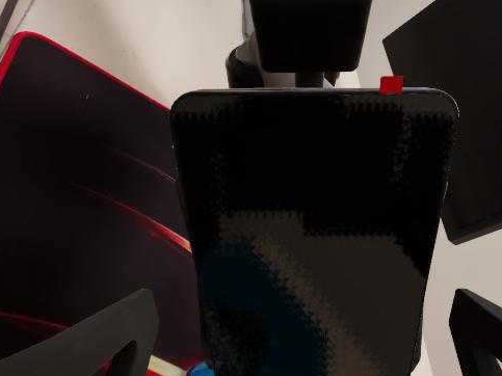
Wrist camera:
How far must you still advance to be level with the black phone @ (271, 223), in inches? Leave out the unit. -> 0.3
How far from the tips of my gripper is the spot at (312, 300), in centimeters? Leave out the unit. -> 1.1
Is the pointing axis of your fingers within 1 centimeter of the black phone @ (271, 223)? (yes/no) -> No.
